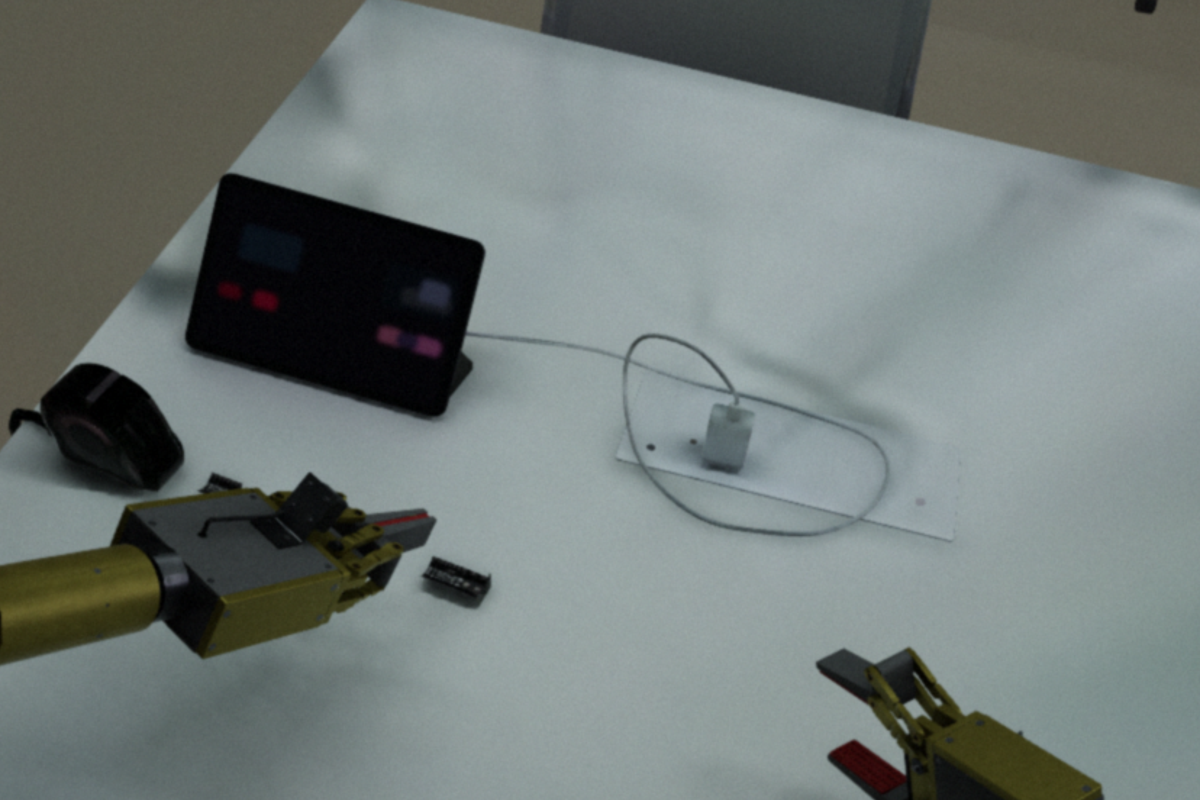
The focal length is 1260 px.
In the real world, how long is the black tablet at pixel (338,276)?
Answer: 23.0 cm.
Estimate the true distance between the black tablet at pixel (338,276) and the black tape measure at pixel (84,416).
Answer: 22.6 cm.
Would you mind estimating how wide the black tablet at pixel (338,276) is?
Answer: 15.0 cm.
